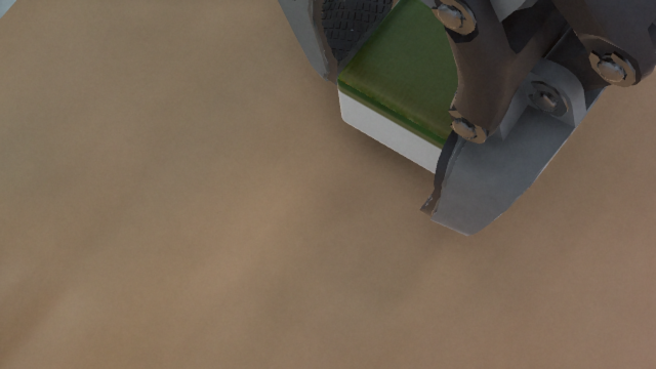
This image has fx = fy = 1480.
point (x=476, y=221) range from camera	29.0 cm.
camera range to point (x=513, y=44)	25.7 cm.
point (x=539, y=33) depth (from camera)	26.1 cm.
